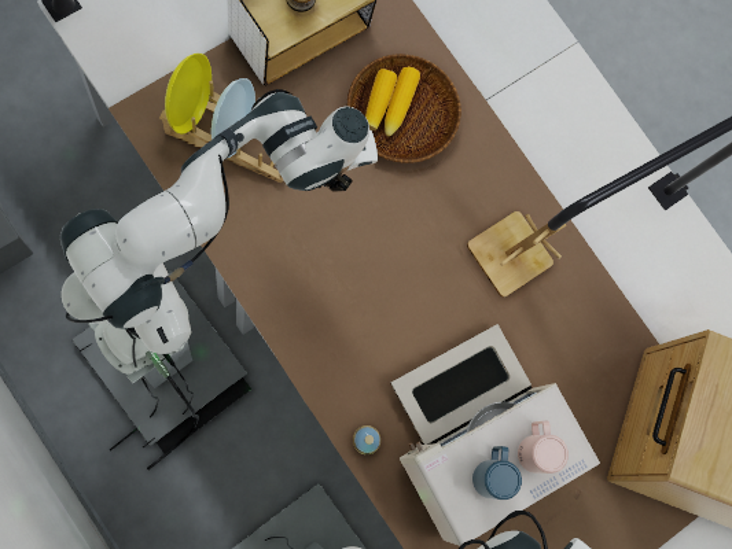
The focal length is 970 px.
Need depth of the blue mug @ (x=507, y=486) from the camera. Measure in metres.
=> roughly 1.97 m
Which one is more in the foreground, the wooden mug stand @ (x=504, y=244) or point (x=37, y=29)?
=> the wooden mug stand @ (x=504, y=244)
Is point (x=670, y=100) in excess of 6 m from the lens? (Y/N)
=> N
Between point (x=317, y=298) and point (x=32, y=102), what's closest to the camera?
=> point (x=317, y=298)
Depth of point (x=473, y=426) from the viewer (metres)?
=> roughly 2.16 m
